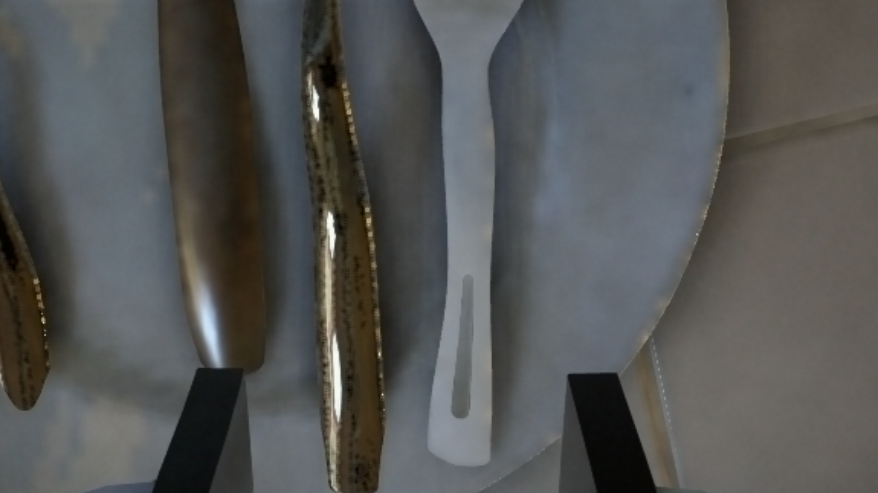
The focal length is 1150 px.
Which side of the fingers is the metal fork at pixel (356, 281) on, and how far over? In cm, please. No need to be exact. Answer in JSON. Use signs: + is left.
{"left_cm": 1}
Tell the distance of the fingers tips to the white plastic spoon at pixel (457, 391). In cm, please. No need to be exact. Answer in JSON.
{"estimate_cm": 8}
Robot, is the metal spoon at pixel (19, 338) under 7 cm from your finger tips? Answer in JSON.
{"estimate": false}
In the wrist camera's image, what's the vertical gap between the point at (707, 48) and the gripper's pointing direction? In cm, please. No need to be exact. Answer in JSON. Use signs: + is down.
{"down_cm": -4}
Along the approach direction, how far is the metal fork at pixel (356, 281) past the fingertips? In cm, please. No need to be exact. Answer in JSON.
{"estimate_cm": 7}
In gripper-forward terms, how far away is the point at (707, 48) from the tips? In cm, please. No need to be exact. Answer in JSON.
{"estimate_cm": 7}
